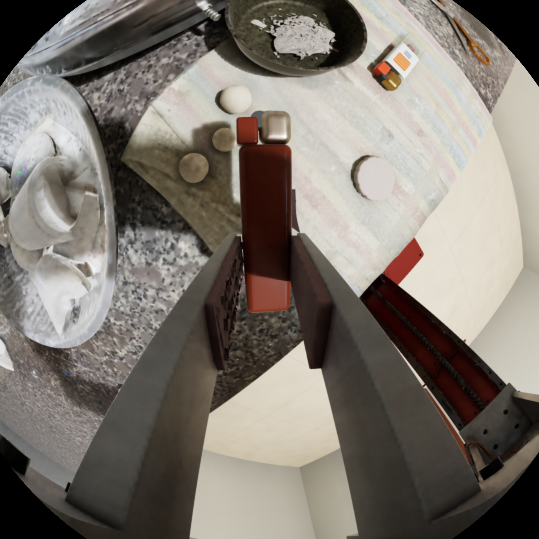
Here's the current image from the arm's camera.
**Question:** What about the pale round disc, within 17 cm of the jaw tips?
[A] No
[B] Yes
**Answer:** [B]

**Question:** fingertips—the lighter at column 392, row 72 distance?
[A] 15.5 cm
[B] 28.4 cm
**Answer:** [A]

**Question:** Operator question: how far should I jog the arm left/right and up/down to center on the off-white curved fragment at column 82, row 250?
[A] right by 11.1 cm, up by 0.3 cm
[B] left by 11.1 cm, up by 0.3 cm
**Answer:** [B]

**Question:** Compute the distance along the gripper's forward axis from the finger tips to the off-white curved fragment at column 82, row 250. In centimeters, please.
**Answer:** 0.9 cm

